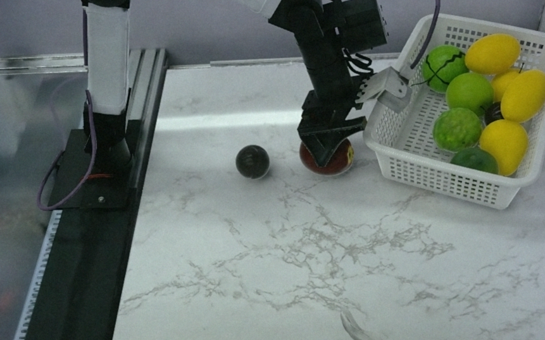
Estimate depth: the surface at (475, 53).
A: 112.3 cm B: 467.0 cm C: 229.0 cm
A: 112.3 cm
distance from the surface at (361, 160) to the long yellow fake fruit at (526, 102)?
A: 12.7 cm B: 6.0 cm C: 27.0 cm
C: 27.0 cm
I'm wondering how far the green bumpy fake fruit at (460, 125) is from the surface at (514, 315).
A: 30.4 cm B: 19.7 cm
A: 30.4 cm
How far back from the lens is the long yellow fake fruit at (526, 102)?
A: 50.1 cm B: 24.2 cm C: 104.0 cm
C: 104.0 cm
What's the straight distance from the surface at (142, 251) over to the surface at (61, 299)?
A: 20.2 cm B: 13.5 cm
B: 13.5 cm
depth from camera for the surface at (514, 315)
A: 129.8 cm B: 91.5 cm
B: 91.5 cm
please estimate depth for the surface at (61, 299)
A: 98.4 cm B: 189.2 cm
A: 98.4 cm
